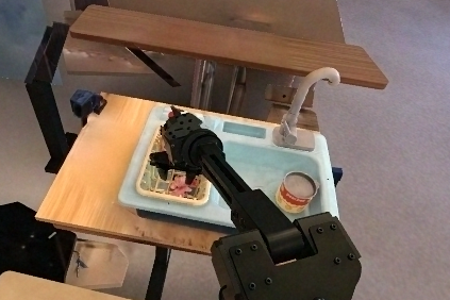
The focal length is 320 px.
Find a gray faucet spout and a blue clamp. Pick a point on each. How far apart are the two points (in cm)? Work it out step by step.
Gray faucet spout: pixel (299, 100), depth ≈ 61.1 cm
Blue clamp: pixel (85, 98), depth ≈ 73.0 cm
Difference in the image plane ≈ 44.8 cm
Depth difference = 73.0 - 61.1 = 11.9 cm
Straight-line distance = √(difference in the image plane² + depth difference²) = √(44.8² + 11.9²) = 46.4 cm
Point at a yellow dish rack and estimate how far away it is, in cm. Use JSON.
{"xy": [200, 201], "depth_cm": 55.7}
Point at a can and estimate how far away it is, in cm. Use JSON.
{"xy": [287, 198], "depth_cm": 61.3}
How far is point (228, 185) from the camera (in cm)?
30.2
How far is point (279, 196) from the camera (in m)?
0.64
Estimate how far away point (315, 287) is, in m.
0.21
